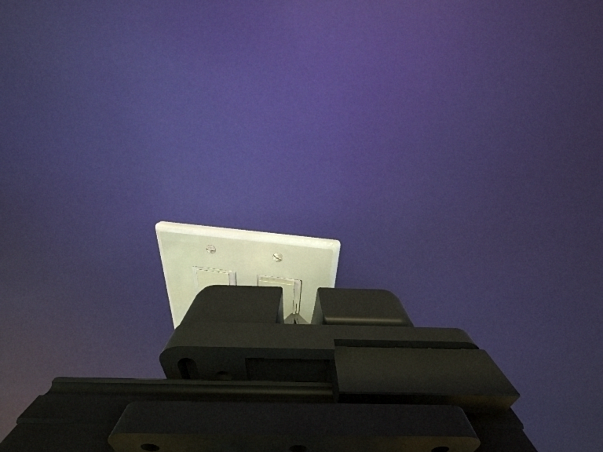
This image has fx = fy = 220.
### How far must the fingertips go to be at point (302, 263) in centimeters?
4.5cm

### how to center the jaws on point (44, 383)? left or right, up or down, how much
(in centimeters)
28.4cm to the left; 13.9cm down

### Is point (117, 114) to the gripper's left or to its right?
Left

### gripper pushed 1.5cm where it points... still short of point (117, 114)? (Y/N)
Y

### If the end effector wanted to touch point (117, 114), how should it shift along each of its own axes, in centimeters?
10.3cm to the left; 13.1cm up; 3.7cm forward

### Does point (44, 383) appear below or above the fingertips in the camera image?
Below

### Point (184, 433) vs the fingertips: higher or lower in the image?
Lower

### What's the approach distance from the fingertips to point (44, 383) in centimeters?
2.9cm

